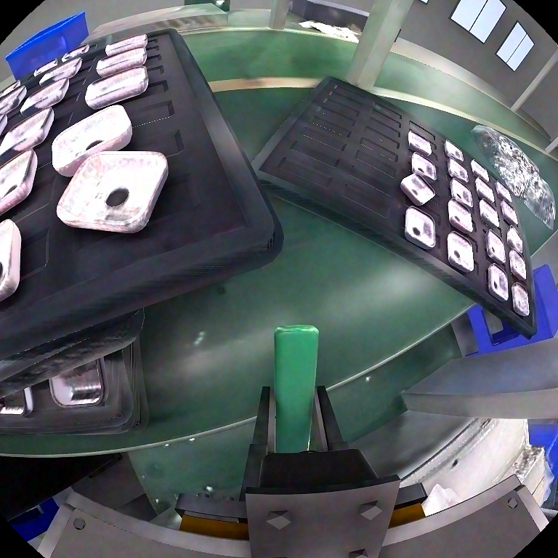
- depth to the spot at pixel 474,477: 140 millimetres
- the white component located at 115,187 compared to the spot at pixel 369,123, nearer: the white component located at 115,187
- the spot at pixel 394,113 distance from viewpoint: 324 millimetres
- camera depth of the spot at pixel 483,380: 182 millimetres
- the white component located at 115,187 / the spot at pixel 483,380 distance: 327 millimetres
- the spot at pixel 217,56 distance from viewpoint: 337 millimetres
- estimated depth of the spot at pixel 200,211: 88 millimetres
